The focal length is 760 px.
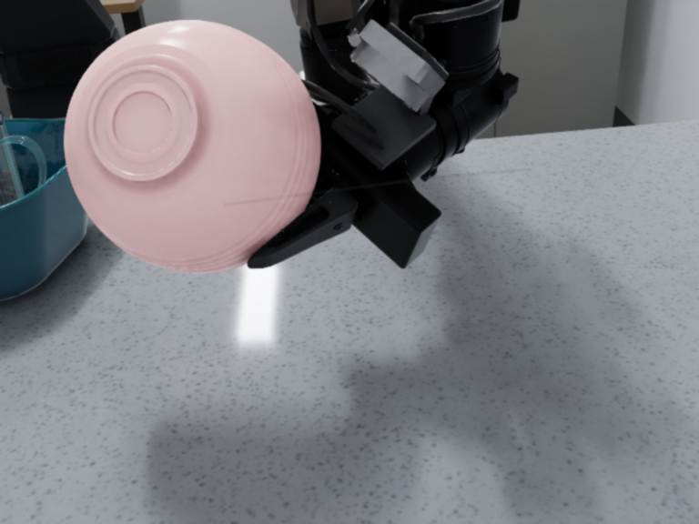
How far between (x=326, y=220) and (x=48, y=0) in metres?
0.63

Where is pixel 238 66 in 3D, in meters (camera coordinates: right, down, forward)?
(-0.057, -0.100, 0.388)

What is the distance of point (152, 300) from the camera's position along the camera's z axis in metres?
0.59

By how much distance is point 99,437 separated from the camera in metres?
0.47

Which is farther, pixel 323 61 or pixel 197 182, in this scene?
pixel 323 61

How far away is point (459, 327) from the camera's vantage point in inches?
21.06

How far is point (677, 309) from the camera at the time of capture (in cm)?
53.5

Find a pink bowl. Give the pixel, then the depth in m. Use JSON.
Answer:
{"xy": [149, 125], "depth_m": 0.376}

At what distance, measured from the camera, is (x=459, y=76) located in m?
0.45

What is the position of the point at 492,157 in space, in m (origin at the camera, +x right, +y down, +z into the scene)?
(0.148, -0.107, 0.780)

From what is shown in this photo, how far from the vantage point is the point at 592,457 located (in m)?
0.42

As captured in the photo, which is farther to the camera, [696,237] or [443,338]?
[696,237]

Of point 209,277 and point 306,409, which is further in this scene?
point 209,277

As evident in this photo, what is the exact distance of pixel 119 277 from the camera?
2.055ft

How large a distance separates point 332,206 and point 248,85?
0.09m

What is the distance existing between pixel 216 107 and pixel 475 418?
237mm

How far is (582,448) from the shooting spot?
43.0 cm

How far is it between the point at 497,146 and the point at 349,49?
208 millimetres
